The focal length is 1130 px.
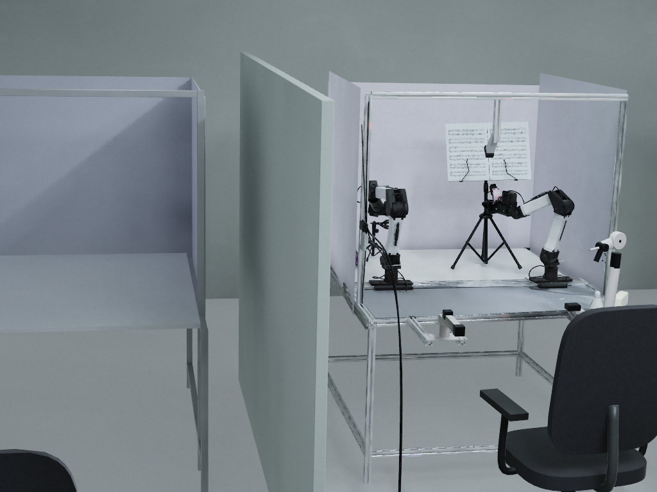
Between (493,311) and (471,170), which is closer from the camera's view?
(493,311)

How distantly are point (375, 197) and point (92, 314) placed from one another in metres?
1.479

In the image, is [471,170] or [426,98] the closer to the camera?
[426,98]

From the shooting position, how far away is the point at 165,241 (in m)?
5.980

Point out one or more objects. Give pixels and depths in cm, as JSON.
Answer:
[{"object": "black music stand", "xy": [485, 248], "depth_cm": 579.5}]

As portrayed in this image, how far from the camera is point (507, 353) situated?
6.417 meters

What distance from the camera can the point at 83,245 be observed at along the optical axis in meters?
5.913

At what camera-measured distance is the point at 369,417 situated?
4.942 meters

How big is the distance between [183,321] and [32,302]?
2.439 ft

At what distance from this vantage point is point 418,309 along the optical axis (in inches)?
197.11

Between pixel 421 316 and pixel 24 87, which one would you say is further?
pixel 24 87

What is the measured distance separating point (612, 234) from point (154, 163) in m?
2.464

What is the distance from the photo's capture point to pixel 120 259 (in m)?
5.790

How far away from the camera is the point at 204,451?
15.795ft

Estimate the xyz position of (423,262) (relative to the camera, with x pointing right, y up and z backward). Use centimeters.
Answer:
(49.6, -8.8, -587.6)

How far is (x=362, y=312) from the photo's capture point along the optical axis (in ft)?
16.255

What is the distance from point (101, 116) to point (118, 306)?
4.190 feet

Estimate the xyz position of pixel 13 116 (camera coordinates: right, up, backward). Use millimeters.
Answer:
(-1591, 657, -5709)
